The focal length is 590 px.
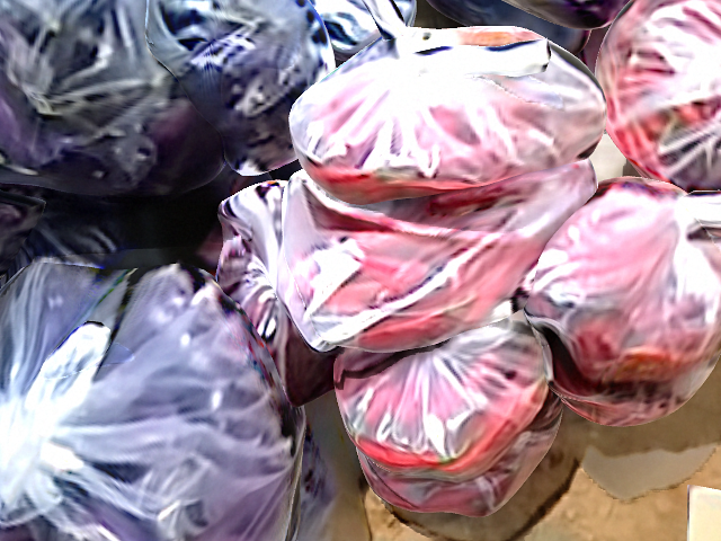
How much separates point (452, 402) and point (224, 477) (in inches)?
8.47

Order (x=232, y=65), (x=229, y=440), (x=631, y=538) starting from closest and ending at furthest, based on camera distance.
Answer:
(x=229, y=440) < (x=232, y=65) < (x=631, y=538)

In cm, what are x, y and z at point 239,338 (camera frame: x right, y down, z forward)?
(-11.8, 6.6, 57.5)

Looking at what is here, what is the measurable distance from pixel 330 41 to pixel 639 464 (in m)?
0.593

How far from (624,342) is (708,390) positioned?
233mm

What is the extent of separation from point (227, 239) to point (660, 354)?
17.64 inches

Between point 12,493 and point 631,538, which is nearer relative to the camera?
point 12,493

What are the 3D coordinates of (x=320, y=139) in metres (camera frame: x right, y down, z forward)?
(-0.036, -0.118, 0.531)

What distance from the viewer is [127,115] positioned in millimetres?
546

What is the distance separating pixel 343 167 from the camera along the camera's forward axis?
523 mm

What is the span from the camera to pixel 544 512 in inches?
26.31

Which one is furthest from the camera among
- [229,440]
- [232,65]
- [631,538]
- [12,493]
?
[631,538]

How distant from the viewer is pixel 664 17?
618 millimetres

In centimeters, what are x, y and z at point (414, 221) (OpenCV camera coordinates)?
(5.0, -4.6, 55.0)

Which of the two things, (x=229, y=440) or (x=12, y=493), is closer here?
(x=12, y=493)

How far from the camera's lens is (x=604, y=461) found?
67.7 centimetres

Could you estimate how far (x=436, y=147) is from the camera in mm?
508

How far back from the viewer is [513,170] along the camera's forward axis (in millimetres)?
529

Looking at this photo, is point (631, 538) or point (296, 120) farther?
point (631, 538)

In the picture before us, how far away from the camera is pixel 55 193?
0.624 metres

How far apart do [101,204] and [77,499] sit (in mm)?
305

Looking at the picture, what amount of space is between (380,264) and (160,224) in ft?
0.808

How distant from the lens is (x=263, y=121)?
63.2 cm
